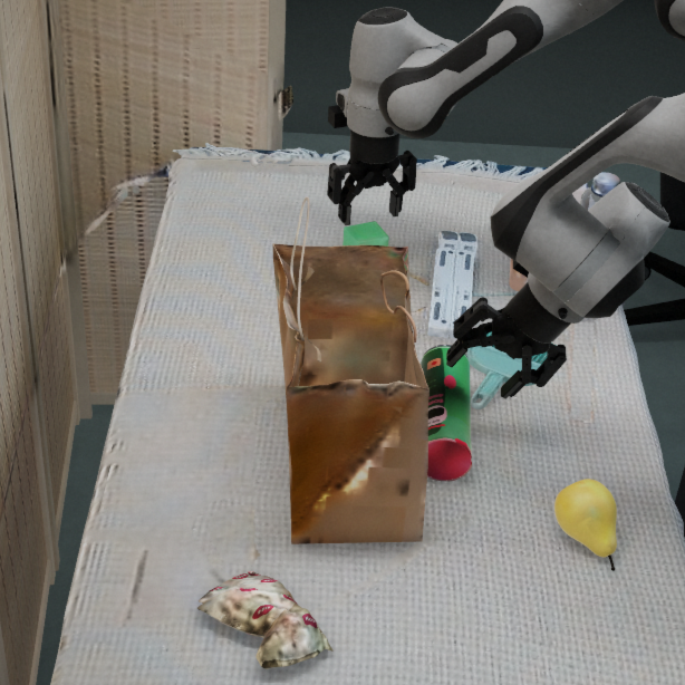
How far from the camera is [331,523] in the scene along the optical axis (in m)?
1.57

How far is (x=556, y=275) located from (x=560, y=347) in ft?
0.76

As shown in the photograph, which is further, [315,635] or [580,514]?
[580,514]

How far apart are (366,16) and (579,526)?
783 millimetres

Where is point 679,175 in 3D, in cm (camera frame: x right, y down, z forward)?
(34.5, -17.1, 134.1)

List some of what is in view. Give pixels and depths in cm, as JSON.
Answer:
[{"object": "crumpled packet", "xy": [249, 592], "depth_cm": 146.8}, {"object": "folded laptop stand", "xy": [462, 273], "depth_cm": 206.3}, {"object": "yellow pear", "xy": [581, 503], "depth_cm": 157.8}, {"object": "brown paper bag", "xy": [338, 411], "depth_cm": 146.5}]

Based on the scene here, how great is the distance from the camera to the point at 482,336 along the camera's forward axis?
5.455 feet

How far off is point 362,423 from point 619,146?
0.41 meters

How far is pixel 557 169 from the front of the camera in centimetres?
142.5

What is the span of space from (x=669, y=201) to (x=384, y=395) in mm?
1550

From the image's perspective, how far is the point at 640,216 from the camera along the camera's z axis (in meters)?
1.50

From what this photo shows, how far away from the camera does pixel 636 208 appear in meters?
1.50

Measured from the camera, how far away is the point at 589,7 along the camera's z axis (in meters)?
1.69

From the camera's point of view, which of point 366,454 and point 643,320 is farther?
point 643,320

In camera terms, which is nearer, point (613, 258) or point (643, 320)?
point (613, 258)

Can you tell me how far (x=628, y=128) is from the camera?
1.36 meters

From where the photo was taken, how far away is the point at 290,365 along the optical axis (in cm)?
159.8

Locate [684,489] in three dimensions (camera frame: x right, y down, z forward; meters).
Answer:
(0.591, 0.253, 2.264)
